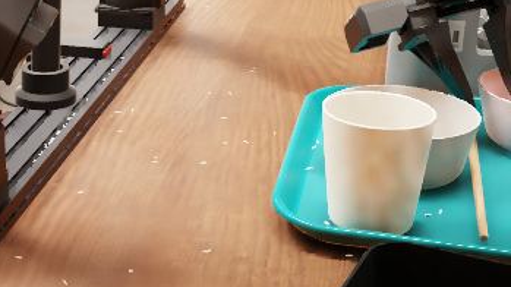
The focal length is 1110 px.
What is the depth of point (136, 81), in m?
1.085
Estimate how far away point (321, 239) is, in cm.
75.4
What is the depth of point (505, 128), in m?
0.893
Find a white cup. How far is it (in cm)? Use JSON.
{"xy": [379, 182], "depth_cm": 73.3}
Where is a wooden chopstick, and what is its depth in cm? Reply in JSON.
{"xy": [472, 155], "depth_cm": 87.9}
